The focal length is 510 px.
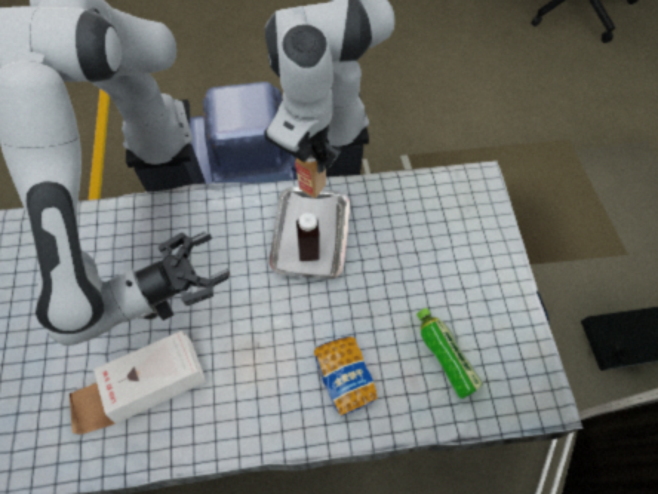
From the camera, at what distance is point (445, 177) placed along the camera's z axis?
1399 mm

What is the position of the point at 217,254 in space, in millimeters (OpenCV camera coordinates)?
(-283, 19, 1286)

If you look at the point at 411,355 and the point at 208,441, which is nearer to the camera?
the point at 208,441

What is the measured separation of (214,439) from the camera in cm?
109.3

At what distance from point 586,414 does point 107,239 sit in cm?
150.5

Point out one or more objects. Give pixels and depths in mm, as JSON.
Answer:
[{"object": "white lamp box", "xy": [166, 376], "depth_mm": 1068}, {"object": "metal tray", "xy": [343, 206], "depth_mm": 1341}, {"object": "dark purple juice bottle", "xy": [310, 245], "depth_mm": 1204}, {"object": "light brown drink bottle", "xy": [314, 184], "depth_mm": 1121}, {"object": "green drink bottle", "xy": [461, 365], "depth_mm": 1110}]

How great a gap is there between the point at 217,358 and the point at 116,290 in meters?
0.319

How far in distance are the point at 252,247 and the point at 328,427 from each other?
47.9cm

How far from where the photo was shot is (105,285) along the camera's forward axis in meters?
0.949

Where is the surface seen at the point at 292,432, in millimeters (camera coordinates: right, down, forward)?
(-79, 403, 1102)

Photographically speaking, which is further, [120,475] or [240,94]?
[240,94]

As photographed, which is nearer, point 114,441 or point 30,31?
point 30,31

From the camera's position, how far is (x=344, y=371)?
1.137 m

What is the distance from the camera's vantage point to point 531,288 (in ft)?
4.134

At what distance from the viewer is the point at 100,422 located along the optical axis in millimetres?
1101

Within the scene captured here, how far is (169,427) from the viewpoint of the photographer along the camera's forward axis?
1101 millimetres

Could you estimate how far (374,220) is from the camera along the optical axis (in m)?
1.336

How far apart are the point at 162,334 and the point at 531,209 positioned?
1669 mm
